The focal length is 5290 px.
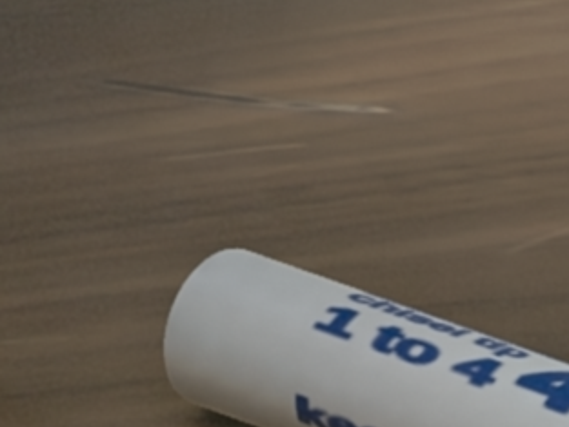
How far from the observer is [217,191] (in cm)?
64.7

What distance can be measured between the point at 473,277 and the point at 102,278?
4.4 centimetres

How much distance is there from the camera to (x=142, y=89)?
0.682 meters

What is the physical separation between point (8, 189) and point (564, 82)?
0.082 m

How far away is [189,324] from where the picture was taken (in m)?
0.572

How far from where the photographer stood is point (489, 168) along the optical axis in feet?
2.154

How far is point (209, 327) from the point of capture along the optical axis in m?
0.570

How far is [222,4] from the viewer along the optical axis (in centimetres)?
71.5

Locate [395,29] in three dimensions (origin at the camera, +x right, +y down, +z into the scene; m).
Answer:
(0.015, -0.025, 0.706)

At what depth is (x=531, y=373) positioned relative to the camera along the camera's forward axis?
1.798ft

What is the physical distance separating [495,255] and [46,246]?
5.3 cm

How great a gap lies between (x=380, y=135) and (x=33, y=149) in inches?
1.73

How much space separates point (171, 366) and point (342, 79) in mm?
119

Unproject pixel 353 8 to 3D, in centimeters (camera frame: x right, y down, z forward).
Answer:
(0.9, -2.8, 71.4)

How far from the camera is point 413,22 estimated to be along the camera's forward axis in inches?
27.92

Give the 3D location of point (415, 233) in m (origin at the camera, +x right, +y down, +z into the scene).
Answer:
(0.016, 0.002, 0.635)

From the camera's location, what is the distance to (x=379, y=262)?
0.626m
